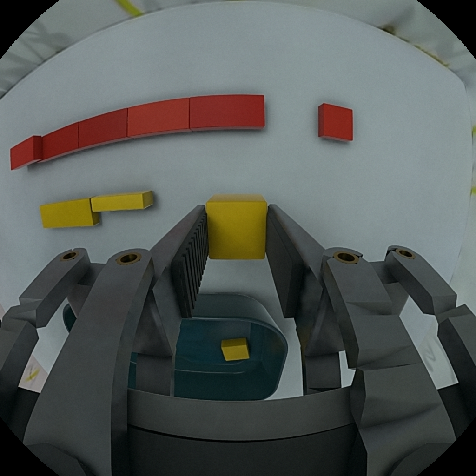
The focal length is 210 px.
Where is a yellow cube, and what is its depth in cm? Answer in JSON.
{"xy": [227, 241], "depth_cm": 9.9}
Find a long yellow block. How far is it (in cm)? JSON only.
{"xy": [78, 211], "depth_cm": 16.0}
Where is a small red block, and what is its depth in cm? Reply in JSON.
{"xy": [342, 122], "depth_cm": 13.9}
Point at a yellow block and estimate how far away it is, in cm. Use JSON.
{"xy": [114, 200], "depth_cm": 14.9}
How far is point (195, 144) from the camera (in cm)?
15.8
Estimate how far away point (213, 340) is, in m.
0.228
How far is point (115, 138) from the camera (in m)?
0.140
